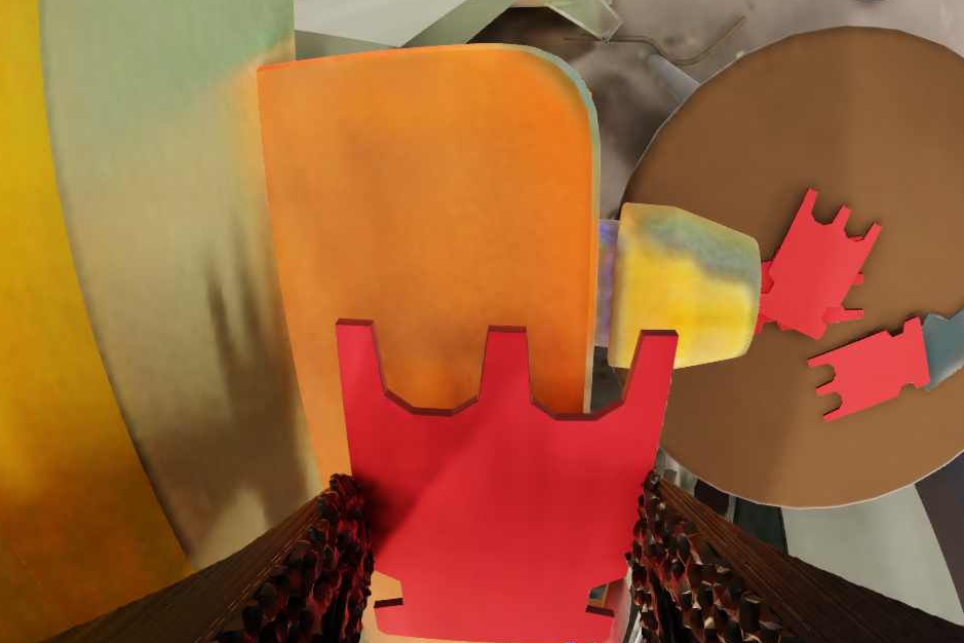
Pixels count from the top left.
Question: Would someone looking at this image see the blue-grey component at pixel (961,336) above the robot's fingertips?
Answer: yes

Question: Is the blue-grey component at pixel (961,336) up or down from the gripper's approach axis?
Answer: down

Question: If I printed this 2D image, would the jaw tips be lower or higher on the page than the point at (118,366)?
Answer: lower

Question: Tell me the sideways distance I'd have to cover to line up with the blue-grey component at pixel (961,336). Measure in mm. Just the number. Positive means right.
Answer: 285

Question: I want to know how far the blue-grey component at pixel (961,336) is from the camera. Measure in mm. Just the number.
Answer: 244

